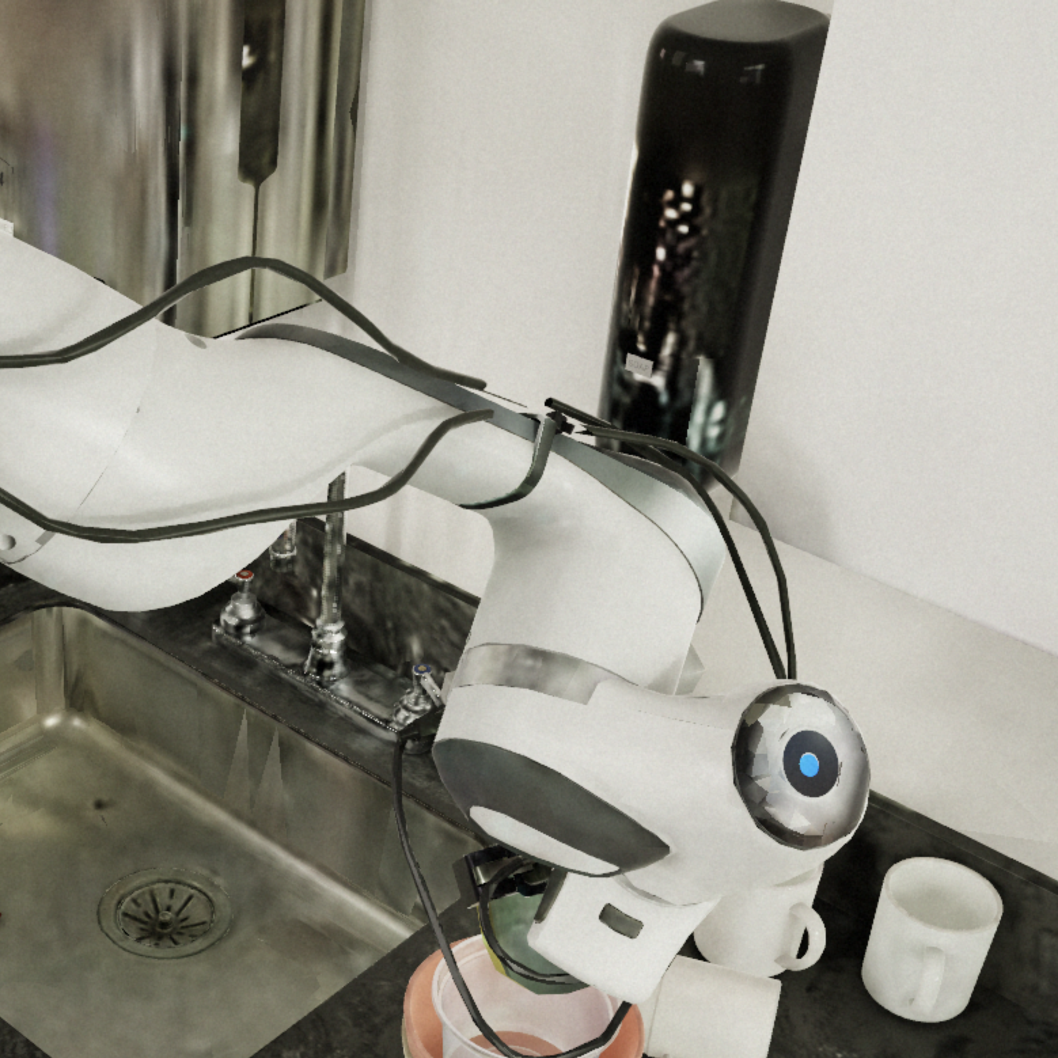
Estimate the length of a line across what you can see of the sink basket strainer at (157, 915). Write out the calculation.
Physical size ≈ 8.1 cm
Edges: (118, 915), (212, 915)
Size in pixels = 212 − 118 = 94 px
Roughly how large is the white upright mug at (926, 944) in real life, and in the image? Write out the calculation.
Physical size ≈ 11.4 cm
Edges: (902, 1017), (954, 862)
Size in pixels = √((954 − 902)² + (1017 − 862)²) = 163 px
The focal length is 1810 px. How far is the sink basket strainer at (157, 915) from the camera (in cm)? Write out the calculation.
Distance from the camera = focal length × physical size / size in pixels = 1810 × 8.1 / 94 = 156.0 cm
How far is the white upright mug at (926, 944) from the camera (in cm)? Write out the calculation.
Distance from the camera = focal length × physical size / size in pixels = 1810 × 11.4 / 163 = 126.6 cm
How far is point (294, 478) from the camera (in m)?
0.694
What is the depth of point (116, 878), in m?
1.576
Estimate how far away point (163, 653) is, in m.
1.605
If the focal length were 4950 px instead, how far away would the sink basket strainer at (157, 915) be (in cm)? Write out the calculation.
Distance from the camera = focal length × physical size / size in pixels = 4950 × 8.1 / 94 = 426.5 cm
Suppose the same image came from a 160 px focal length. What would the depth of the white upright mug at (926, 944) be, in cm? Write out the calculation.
Distance from the camera = focal length × physical size / size in pixels = 160 × 11.4 / 163 = 11.2 cm
